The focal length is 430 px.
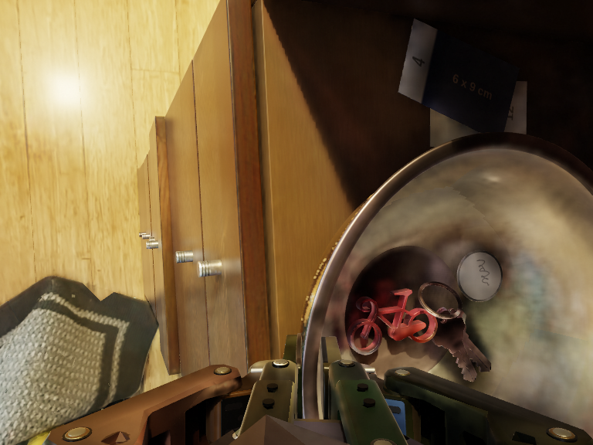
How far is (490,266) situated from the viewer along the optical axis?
266 mm

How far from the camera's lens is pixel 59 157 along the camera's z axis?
119.2cm

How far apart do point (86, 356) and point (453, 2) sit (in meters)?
1.19

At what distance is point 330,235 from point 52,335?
1069 millimetres

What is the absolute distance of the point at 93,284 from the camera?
4.012 feet

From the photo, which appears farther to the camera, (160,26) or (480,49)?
(160,26)

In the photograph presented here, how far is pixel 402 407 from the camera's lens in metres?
0.13

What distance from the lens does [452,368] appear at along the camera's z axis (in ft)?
0.90

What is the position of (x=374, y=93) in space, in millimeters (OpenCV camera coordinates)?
(51, -85, 285)

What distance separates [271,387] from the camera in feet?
0.38

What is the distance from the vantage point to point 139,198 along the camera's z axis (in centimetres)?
121.1

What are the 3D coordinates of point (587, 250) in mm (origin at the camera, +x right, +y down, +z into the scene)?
(161, 16, 240)

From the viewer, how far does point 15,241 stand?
115.1cm

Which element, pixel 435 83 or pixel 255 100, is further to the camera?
pixel 435 83

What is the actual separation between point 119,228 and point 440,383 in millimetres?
1248

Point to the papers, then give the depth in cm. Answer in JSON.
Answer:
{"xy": [443, 68], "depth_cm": 30.3}

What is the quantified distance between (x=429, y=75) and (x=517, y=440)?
0.825 feet
